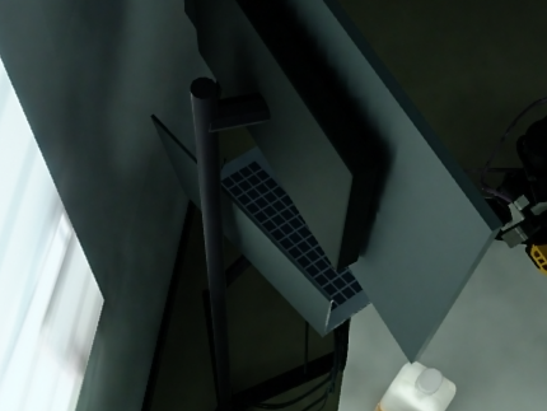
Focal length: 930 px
Question: Camera distance of the white bottle seen at (408, 406) in feet? Number only.
Answer: 4.5

Question: Could you tell me how far apart the surface at (534, 37) and the white bottle seen at (408, 406) really are in feet? Number only.
Answer: 5.6

Question: Between the surface at (185, 228) and the surface at (391, 316), what's closest to the camera?
Answer: surface at (391, 316)

Question: Depth of the surface at (424, 313) from the viewer in feet? Number only.
Answer: 3.4

Question: Calculate the distance from the surface at (391, 316) to the surface at (424, 313). (in feet) Number only.
Answer: 0.3

